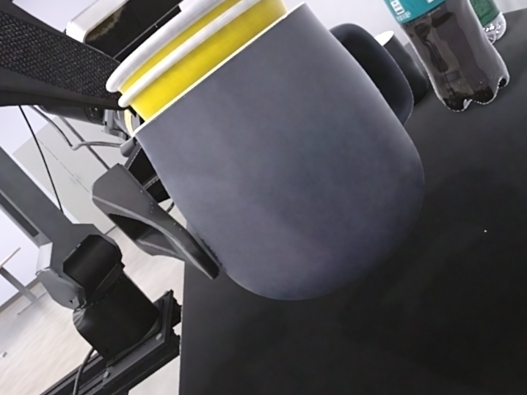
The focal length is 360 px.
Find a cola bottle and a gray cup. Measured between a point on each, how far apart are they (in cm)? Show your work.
Cola bottle: pixel (440, 39), depth ≈ 34.9 cm
Gray cup: pixel (325, 169), depth ≈ 10.6 cm
Offset across the image ≈ 22.4 cm
Depth offset = 34.9 - 10.6 = 24.3 cm
Distance = sqrt(offset across the image^2 + depth offset^2) = sqrt(22.4^2 + 24.3^2) = 33.0 cm
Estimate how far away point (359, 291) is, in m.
0.28
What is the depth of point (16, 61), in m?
0.13
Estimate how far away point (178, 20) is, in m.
0.10
